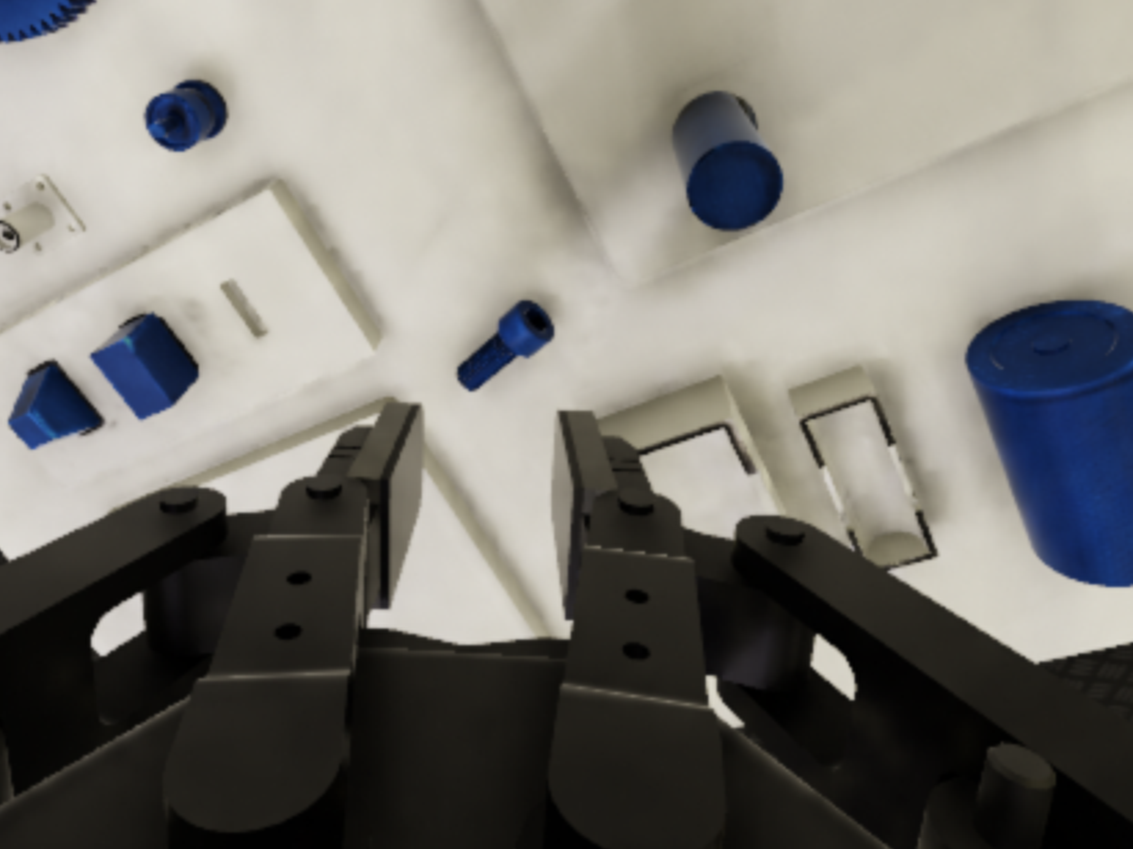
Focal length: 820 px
Is the blue upright peg seen at (737,155)'s width bigger than 3 centimetres?
[A] Yes [B] No
Answer: [B]
